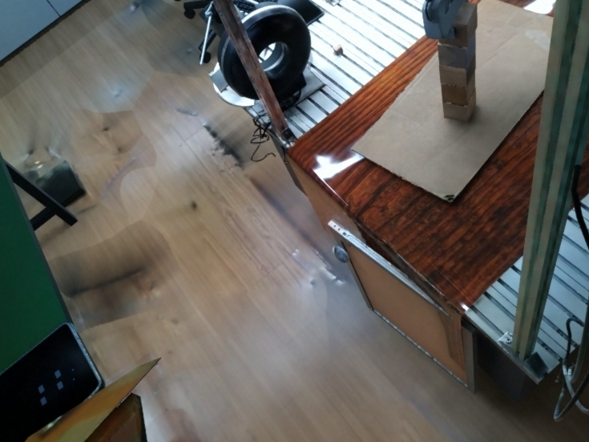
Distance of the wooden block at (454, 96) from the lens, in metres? 1.29 m
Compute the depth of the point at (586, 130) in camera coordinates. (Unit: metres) 0.48 m
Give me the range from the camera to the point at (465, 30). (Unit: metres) 1.12 m
